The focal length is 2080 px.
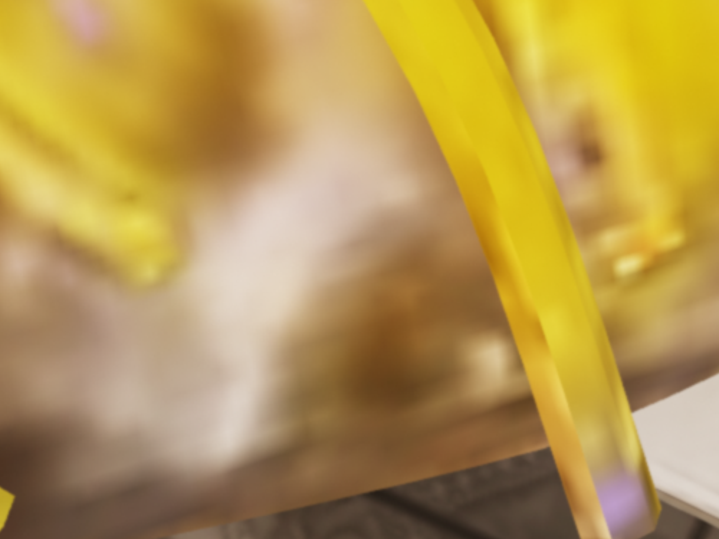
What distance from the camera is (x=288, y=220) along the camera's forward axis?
6.5cm

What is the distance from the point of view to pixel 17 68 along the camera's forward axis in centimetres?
6.3

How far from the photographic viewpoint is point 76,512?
0.219 feet

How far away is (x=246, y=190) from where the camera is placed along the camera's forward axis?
0.065 meters

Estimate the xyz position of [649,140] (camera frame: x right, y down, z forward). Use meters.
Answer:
(0.009, -0.004, 0.066)

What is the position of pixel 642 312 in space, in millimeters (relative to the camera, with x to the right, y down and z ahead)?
(9, 1, 68)

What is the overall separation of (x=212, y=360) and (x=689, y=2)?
19 mm

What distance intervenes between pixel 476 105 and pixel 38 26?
2.2 centimetres

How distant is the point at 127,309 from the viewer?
0.216 feet

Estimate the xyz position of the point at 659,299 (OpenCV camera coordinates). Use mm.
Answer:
(10, 1, 68)

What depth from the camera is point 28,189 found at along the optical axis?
0.211 ft

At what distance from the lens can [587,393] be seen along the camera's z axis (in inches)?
1.87

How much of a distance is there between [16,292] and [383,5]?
2.4 centimetres

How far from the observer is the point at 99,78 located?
63 millimetres

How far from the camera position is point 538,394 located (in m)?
0.048
